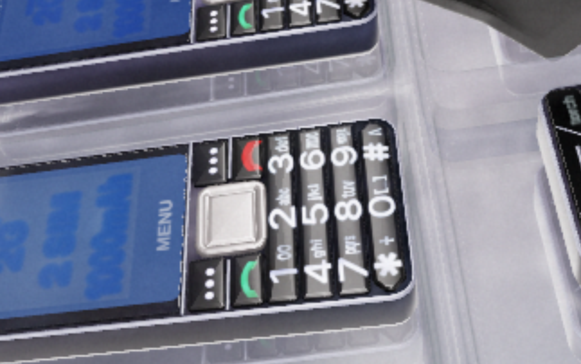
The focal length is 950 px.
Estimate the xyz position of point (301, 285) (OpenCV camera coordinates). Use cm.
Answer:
(0.2, 2.2, 19.9)

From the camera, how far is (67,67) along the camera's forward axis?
0.845 ft

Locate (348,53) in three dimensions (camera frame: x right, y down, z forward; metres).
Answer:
(0.015, -0.034, 0.258)

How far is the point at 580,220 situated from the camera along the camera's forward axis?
0.647ft

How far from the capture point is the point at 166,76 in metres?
0.26

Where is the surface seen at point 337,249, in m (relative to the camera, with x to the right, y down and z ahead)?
(0.010, 0.015, 0.204)

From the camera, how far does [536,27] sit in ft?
0.76

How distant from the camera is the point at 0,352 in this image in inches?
8.16

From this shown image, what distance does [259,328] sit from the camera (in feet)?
0.66

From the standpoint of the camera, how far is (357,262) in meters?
0.20

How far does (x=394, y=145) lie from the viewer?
22.1 cm

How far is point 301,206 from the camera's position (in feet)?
0.70
